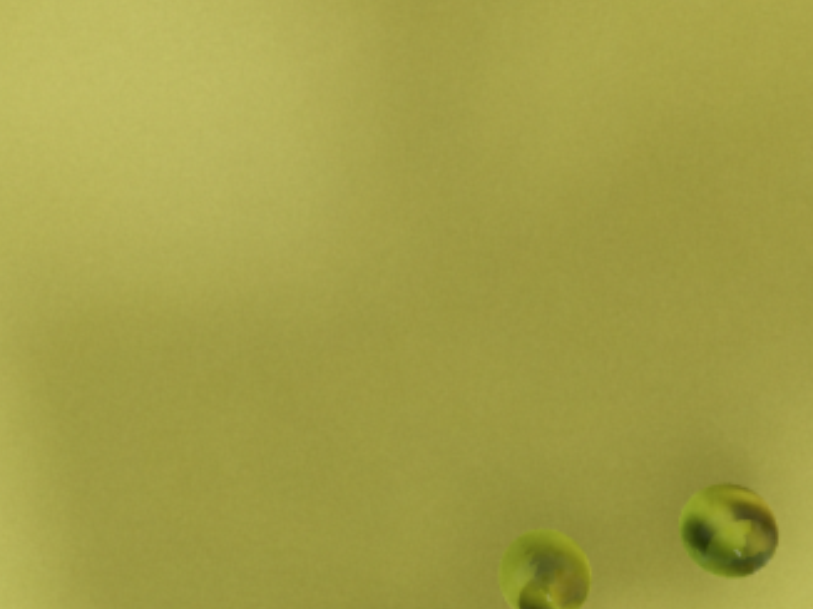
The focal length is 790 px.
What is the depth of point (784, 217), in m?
0.10
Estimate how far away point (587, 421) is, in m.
0.11
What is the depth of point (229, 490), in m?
0.11
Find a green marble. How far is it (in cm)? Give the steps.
Location: (724, 515)
Edges: (728, 482), (728, 579)
Size in the image = 579 - 482 = 97 px
Real size ≈ 1.3 cm
Distance from the camera = focal length · real size / size in the image = 790 · 1.3 / 97 = 10.6 cm
